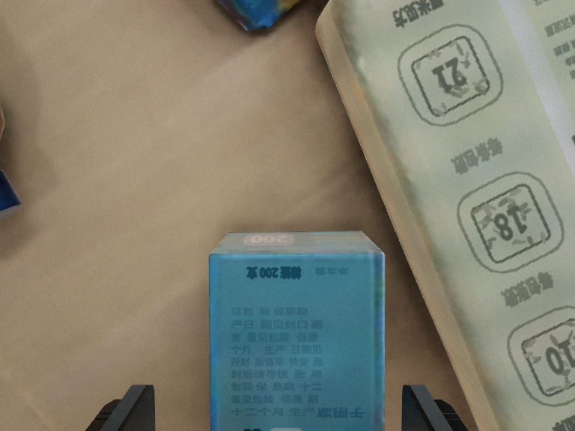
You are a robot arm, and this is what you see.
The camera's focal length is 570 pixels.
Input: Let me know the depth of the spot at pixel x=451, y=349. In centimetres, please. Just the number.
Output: 28
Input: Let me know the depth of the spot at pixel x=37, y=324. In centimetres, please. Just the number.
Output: 30
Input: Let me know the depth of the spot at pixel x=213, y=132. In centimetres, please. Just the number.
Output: 29
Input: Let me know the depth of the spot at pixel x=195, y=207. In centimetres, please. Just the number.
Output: 30
